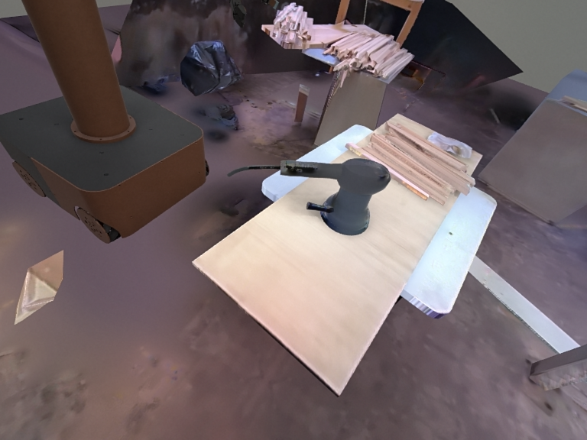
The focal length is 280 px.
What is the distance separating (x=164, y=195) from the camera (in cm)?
101.4

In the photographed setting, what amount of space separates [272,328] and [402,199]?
0.488 metres

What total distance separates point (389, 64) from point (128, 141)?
3.566 ft

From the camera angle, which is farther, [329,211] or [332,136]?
[332,136]

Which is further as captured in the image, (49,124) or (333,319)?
(49,124)

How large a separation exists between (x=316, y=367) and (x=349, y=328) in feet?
0.294

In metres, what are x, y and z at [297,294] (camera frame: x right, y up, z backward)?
(0.008, -0.136, -0.518)

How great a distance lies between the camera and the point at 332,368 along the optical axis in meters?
0.445

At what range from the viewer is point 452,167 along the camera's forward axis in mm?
869

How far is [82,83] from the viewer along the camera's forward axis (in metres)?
0.796

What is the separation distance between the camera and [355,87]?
49.56 inches

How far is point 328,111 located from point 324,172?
1033 millimetres

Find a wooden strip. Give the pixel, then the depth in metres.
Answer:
[422, 184], 0.790 metres

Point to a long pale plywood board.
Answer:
[312,318]

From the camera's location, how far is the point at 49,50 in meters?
0.733

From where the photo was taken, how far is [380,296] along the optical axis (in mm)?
545

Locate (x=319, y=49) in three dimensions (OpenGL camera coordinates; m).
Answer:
(0.114, 0.762, -1.265)

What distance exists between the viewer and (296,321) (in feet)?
1.587

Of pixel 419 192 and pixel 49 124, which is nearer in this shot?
pixel 419 192

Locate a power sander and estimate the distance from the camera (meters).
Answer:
[340, 206], 0.616 meters
